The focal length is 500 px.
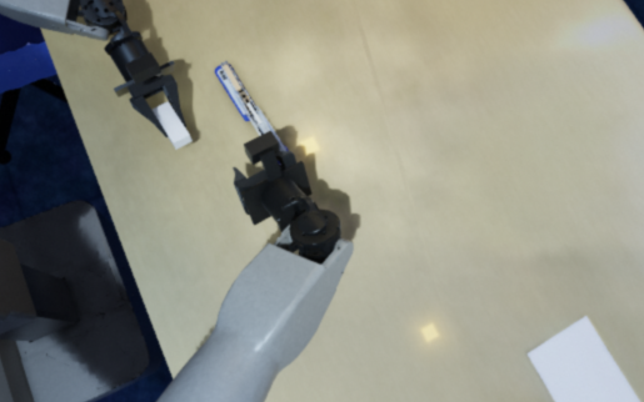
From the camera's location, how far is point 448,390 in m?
0.84

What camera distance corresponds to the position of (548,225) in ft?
3.13

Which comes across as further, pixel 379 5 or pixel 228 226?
pixel 379 5

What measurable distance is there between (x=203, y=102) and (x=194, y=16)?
0.19 m

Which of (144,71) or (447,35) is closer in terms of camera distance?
(144,71)

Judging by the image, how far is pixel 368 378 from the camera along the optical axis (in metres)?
0.83

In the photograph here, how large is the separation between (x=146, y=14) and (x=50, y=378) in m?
0.90

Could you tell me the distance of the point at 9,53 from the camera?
4.007 feet

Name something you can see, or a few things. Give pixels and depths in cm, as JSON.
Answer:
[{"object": "white paper sheet", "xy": [582, 368], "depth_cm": 88.0}, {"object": "white box", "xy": [166, 117], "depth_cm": 84.0}]

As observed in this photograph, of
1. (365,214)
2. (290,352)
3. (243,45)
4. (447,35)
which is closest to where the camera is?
(290,352)

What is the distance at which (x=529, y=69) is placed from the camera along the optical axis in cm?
105.3

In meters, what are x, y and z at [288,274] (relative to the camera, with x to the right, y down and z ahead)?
(-0.040, 0.087, 0.598)

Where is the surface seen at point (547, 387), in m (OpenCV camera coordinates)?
(0.389, 0.323, 0.864)

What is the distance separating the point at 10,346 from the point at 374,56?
1.08 meters

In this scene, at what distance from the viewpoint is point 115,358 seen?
1.27 meters

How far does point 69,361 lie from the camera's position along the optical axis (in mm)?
1253

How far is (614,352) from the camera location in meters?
0.90

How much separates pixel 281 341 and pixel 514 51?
0.82 m
